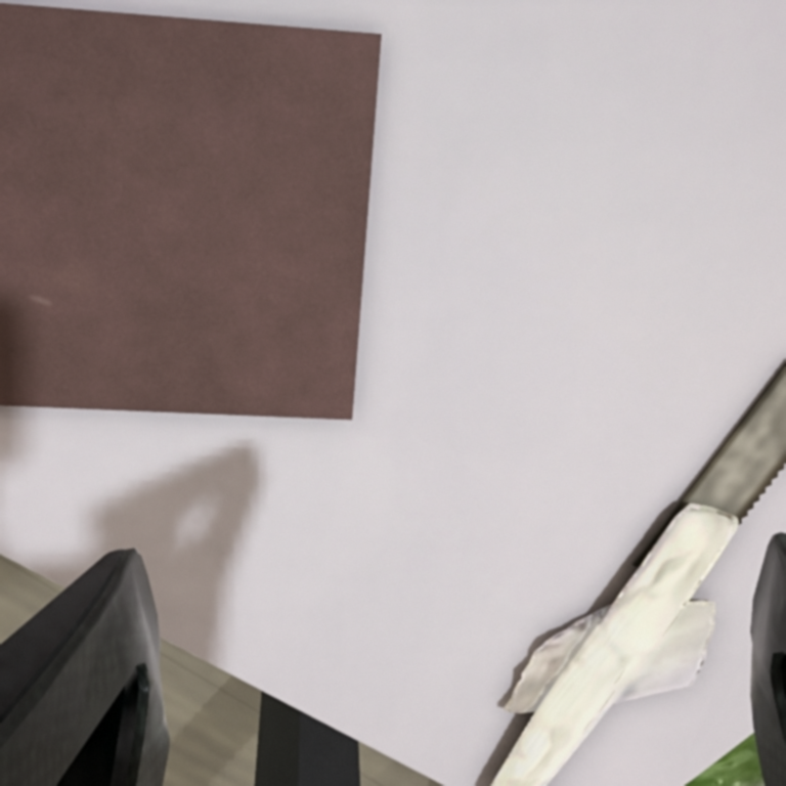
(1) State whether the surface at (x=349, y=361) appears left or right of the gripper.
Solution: left
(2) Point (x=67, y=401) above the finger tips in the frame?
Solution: yes
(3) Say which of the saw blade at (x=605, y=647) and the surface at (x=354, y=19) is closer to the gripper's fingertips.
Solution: the surface at (x=354, y=19)
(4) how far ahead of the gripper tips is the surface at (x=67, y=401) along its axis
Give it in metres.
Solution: 0.130m
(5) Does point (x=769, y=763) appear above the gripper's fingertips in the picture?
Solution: no
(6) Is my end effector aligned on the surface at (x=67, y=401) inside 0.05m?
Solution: no
